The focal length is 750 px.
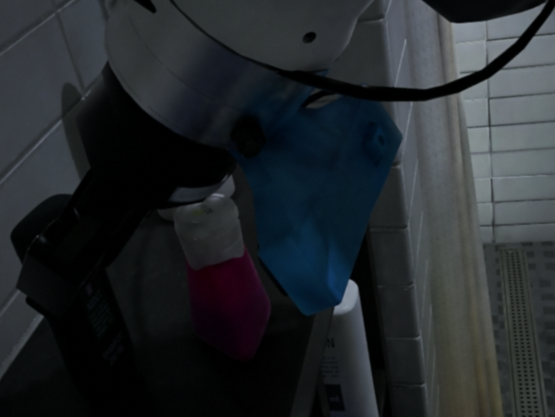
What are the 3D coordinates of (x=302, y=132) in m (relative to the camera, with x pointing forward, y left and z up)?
(0.331, -0.011, 0.033)

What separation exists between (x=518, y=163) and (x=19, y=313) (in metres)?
1.589

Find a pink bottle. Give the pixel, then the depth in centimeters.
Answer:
(224,286), 45.5 centimeters

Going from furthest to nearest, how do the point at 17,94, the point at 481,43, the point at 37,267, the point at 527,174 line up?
the point at 527,174, the point at 481,43, the point at 17,94, the point at 37,267

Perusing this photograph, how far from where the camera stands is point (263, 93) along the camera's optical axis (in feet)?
0.919

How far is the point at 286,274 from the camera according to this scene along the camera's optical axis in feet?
0.968

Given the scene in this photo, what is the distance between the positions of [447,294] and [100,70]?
600 mm

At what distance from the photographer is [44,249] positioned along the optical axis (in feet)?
1.061

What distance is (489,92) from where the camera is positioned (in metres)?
1.816

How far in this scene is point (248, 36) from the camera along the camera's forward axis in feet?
0.852

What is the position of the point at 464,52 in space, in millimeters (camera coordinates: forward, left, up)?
(1774, -440, 368)

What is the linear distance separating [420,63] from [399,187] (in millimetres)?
194

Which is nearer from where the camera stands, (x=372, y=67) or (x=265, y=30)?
(x=265, y=30)

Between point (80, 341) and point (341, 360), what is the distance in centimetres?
33.0

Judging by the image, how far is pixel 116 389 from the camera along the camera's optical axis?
464 mm

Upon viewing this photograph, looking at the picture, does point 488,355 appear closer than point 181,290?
No

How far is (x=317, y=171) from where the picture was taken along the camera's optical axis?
1.050 feet

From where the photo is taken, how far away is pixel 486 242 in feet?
6.734
